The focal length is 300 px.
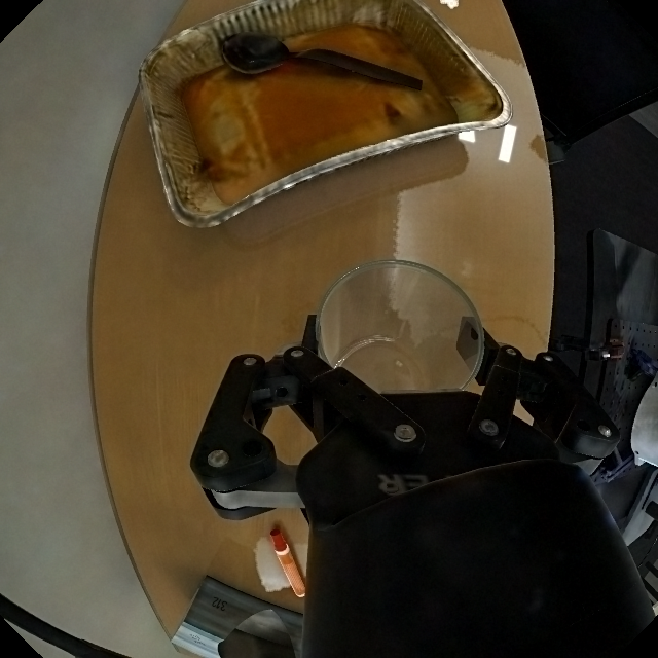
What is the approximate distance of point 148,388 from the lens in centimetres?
28.9

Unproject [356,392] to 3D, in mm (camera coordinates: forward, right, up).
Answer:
(90, 8, -19)

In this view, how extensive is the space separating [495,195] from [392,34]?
0.25 meters

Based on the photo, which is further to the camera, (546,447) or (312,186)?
(312,186)

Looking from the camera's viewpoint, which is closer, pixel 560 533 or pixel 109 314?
pixel 560 533

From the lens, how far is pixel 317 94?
25.1cm

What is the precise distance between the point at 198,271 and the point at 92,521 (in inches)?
15.80

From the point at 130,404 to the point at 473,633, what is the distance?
37.4 centimetres

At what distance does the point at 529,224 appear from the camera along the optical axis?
259mm

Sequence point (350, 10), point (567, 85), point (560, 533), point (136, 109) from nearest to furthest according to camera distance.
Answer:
point (560, 533), point (350, 10), point (136, 109), point (567, 85)

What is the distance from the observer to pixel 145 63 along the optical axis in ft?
0.63

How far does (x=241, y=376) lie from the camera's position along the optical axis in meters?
0.10

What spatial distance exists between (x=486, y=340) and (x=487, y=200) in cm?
20.8

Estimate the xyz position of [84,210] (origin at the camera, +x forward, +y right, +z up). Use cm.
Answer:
(26.7, -30.5, 14.8)

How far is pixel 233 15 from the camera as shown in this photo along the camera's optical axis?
190mm

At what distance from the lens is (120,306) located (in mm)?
283

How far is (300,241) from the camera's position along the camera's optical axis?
271mm
